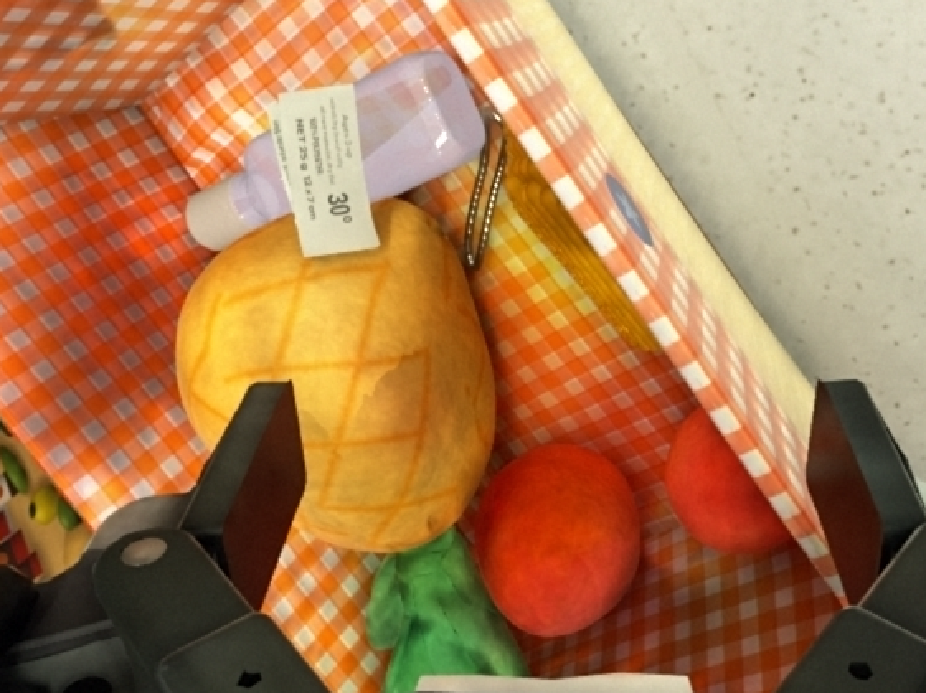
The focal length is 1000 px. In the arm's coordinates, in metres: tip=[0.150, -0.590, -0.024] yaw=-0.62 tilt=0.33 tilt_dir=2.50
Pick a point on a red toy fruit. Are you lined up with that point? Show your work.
Red toy fruit: pixel (565, 583)
Spot straight below the gripper: (653, 242)
Gap right in the image ≈ -0.017 m
Gap up in the image ≈ -0.098 m
Image right, in the arm's axes = (cos(yaw), sin(yaw)) = (cos(-0.62), sin(-0.62)) = (0.814, -0.581)
Image up, in the arm's axes = (-sin(yaw), cos(yaw)) = (0.581, 0.814)
Move = gap right × image right + gap up × image up = -0.017 × (0.814, -0.581) + (-0.098) × (0.581, 0.814) = (-0.071, -0.070) m
New position = tip + move = (0.150, -0.590) + (-0.071, -0.070) = (0.079, -0.660) m
Distance to move = √((-0.071)² + (-0.070)²) = 0.100 m
Lined up (within 0.02 m)? 0.100 ≥ 0.02, so no
